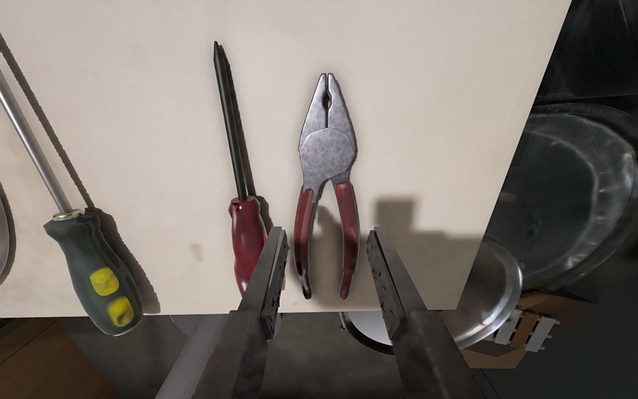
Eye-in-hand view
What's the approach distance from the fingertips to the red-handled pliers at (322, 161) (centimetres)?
Close to 5.3 centimetres.
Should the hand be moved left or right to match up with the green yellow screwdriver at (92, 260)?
Left!
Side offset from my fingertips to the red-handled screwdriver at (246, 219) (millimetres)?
55 millimetres to the left, approximately.
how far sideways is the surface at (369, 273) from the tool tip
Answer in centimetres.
4.4 centimetres to the right, more or less.
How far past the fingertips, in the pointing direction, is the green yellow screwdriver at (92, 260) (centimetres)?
Approx. 3.0 centimetres.
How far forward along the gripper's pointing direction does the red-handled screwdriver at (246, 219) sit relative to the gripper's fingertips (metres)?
Close to 0.037 metres.
